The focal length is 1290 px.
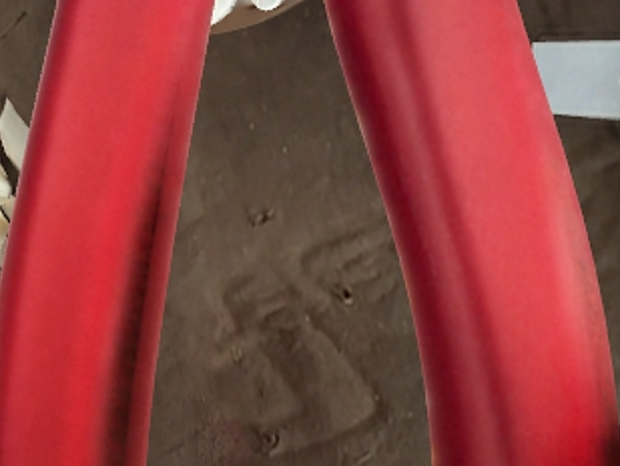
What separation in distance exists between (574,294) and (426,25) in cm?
2.5

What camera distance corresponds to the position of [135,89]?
0.345 feet

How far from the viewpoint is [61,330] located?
105 mm

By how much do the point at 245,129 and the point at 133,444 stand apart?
0.665 ft

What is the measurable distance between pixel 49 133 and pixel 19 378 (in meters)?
0.020

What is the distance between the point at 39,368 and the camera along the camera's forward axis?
10.5 cm

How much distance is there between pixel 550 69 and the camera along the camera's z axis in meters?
0.249

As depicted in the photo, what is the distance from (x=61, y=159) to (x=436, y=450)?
40 millimetres

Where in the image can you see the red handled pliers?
(516,223)

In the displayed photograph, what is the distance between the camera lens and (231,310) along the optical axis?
31.3cm

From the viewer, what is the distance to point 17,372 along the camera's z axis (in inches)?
4.17

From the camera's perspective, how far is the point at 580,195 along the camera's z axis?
250 millimetres

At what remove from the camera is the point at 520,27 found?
107 millimetres

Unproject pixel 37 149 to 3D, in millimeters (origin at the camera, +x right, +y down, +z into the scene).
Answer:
(-23, -7, 106)

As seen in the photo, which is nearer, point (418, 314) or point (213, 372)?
point (418, 314)

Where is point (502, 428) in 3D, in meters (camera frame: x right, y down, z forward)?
(0.016, 0.016, 0.106)
